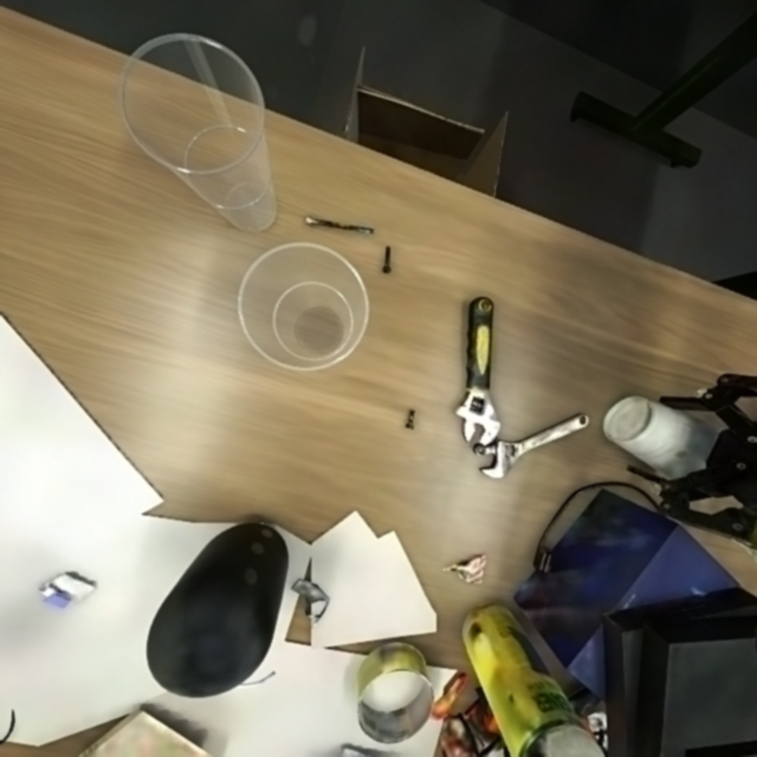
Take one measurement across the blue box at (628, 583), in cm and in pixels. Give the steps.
Actual span: about 17.7 cm
Opposite edges: (556, 656), (684, 528)
Span in the image = sqrt((684 - 556)^2 + (656 - 528)^2) = 181 px
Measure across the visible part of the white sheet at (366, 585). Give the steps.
Actual span: about 15.2 cm
Opposite edges: (356, 511), (374, 639)
Span in the image = sqrt((374 - 356)^2 + (639 - 511)^2) = 129 px
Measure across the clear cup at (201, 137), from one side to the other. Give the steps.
Actual span: about 8.4 cm
Opposite edges: (174, 172), (253, 75)
Span in the image = sqrt((253 - 174)^2 + (172 - 75)^2) = 125 px
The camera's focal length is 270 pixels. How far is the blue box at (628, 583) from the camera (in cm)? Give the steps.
Depth = focal length * actual span / span in the image = 270 * 17.7 / 181 = 26.4 cm
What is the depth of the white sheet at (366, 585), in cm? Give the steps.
Depth = focal length * actual span / span in the image = 270 * 15.2 / 129 = 31.8 cm
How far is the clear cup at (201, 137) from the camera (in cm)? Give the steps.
Depth = focal length * actual span / span in the image = 270 * 8.4 / 125 = 18.1 cm
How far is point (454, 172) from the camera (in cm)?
84.5
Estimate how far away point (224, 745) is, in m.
0.29
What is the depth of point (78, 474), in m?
0.27
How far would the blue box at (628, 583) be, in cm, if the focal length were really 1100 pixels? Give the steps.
Depth = focal length * actual span / span in the image = 1100 * 17.7 / 181 = 107.6 cm
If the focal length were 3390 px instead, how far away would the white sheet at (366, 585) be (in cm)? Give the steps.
Depth = focal length * actual span / span in the image = 3390 * 15.2 / 129 = 399.4 cm
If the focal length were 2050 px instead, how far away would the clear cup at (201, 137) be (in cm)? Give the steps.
Depth = focal length * actual span / span in the image = 2050 * 8.4 / 125 = 137.8 cm
